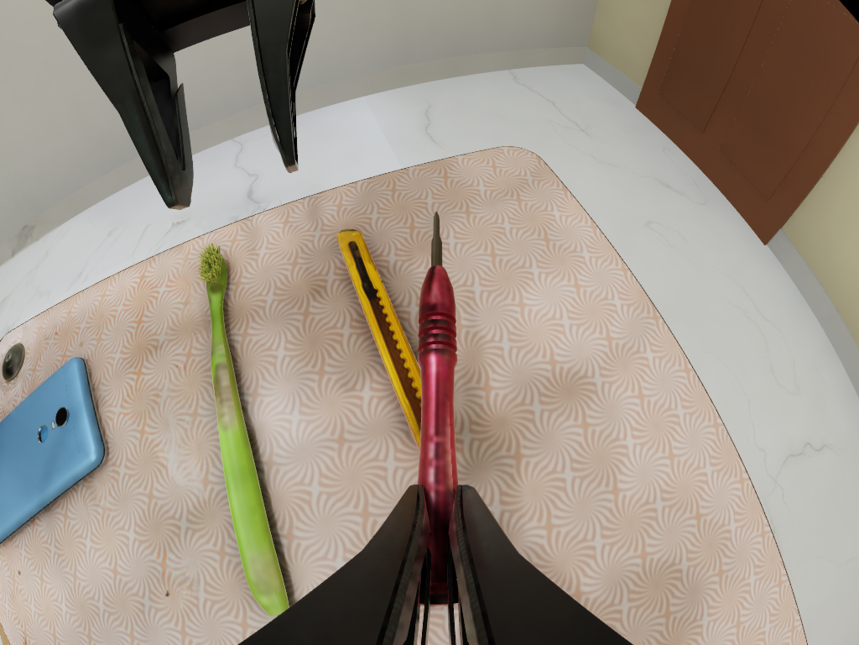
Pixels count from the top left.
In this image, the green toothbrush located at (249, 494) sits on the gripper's left.
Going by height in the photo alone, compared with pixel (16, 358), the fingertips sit lower.
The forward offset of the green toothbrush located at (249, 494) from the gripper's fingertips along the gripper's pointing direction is 41 mm.
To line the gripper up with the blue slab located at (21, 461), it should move 243 mm left and 50 mm down.
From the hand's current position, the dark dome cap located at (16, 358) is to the left.
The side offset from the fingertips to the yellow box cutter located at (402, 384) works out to 15 mm left.
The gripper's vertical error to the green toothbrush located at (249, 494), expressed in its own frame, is 41 mm down.
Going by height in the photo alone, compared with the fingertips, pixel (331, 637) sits lower.
